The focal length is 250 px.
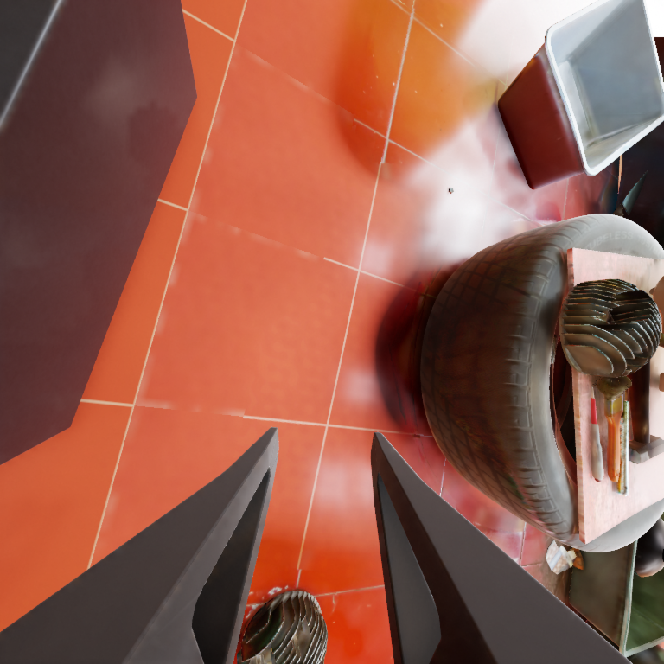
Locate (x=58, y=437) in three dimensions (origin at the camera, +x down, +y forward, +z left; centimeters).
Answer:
(13.9, 32.6, 36.0)

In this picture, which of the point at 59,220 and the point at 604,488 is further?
the point at 604,488

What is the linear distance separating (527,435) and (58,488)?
2.077 ft

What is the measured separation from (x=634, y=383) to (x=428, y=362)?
31.1 cm

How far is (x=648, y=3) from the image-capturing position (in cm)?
93.8

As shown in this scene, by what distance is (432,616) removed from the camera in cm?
6.9

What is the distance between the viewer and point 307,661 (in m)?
0.376

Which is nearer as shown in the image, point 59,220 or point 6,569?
point 59,220

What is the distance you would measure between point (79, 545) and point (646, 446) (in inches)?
33.12

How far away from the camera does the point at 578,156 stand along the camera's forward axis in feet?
1.802

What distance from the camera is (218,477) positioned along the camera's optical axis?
67 millimetres

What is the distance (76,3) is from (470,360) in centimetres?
52.3

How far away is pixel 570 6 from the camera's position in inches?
29.73

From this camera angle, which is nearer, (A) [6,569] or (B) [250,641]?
(A) [6,569]

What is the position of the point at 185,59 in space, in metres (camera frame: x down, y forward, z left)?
(-0.331, 0.301, 0.178)

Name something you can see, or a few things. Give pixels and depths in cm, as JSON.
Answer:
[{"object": "paint brush", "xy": [611, 399], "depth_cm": 35.4}, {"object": "patterned scrap", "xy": [554, 558], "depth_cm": 68.4}, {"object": "grey tray", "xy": [616, 86], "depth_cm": 65.9}]

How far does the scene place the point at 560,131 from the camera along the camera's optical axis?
55.3 centimetres

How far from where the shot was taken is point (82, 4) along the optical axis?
0.163 metres
